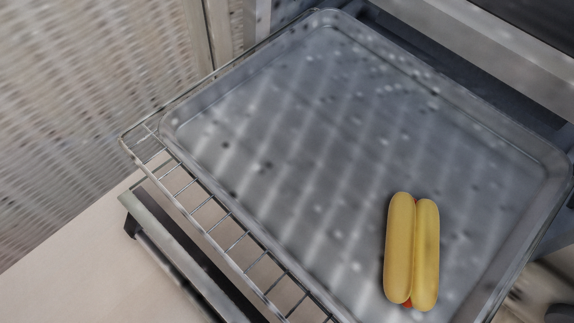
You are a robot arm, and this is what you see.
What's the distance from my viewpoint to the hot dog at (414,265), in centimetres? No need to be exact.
21
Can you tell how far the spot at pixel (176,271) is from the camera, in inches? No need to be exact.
12
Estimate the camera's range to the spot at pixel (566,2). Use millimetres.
199
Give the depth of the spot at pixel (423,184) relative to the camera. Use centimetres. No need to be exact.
26
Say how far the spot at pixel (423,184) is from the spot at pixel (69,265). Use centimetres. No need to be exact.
33
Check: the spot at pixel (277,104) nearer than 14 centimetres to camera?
Nope
